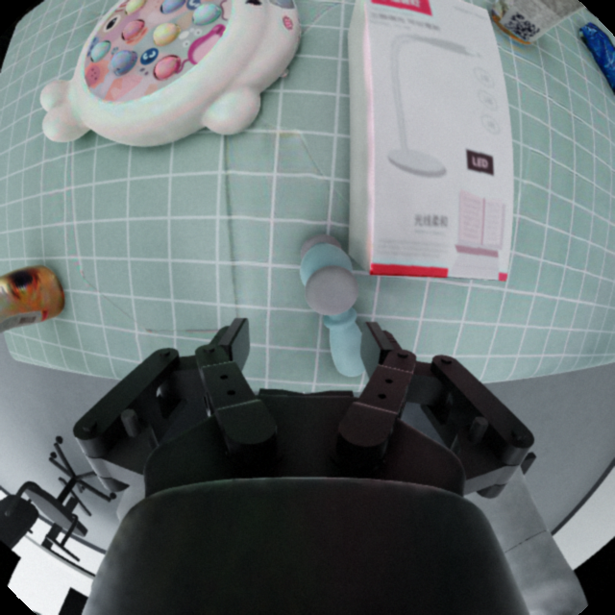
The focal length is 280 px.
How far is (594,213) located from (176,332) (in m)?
0.511

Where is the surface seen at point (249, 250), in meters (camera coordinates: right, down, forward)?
(-0.049, -0.049, 0.234)

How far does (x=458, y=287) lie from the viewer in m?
0.243

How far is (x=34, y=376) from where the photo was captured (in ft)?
3.698

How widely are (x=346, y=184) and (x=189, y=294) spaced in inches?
6.69

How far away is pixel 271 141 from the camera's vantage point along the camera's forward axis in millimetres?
204

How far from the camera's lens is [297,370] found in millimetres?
271

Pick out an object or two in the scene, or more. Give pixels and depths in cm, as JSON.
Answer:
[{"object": "light blue handled toy", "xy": [325, 288], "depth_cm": 16.7}, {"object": "orange drink bottle", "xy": [18, 294], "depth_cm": 18.0}, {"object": "white lamp box", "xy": [432, 91], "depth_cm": 12.0}]

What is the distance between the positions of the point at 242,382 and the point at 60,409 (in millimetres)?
1984

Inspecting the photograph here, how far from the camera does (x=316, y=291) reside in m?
0.168

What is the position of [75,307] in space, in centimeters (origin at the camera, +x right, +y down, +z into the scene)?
(-27.1, 0.1, 25.2)

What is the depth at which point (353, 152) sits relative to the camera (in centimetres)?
19.1

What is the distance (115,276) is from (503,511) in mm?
565

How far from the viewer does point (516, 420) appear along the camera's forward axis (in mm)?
67

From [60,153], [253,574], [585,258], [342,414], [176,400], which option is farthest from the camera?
[585,258]

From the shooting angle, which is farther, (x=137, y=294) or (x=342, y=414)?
(x=137, y=294)

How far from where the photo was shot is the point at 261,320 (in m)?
0.254

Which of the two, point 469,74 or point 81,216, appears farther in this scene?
point 81,216
